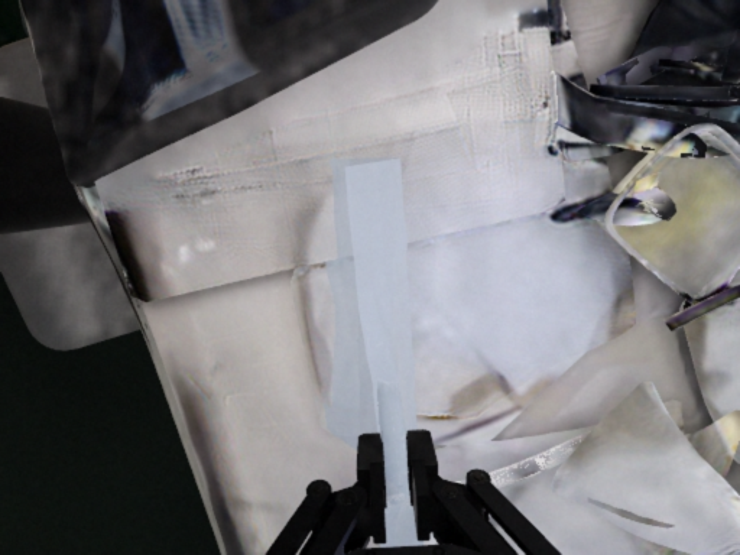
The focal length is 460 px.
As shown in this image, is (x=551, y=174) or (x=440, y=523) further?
(x=551, y=174)

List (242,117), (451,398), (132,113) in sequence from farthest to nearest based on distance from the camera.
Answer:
1. (451,398)
2. (242,117)
3. (132,113)

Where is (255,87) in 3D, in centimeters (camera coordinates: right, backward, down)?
(-6.4, -25.3, -10.5)

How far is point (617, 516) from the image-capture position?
1.119ft

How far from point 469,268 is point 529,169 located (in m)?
0.074

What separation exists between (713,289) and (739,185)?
2.64 inches

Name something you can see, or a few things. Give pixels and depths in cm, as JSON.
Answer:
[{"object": "loose black strips", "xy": [651, 123], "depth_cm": 27.1}]

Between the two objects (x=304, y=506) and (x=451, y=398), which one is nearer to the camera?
(x=304, y=506)

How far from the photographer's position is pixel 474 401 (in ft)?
1.075

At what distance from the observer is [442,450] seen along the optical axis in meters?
0.337

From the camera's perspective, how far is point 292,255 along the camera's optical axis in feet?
0.984

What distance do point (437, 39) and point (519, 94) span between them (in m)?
0.060

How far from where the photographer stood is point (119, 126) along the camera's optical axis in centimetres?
23.8

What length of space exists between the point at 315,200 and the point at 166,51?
11.6 centimetres

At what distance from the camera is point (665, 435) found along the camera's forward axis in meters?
0.295

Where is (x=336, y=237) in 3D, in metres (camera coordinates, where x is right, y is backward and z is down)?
(-0.022, -0.298, -0.026)

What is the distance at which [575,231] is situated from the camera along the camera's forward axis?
30.5cm

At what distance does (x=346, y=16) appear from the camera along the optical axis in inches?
8.07
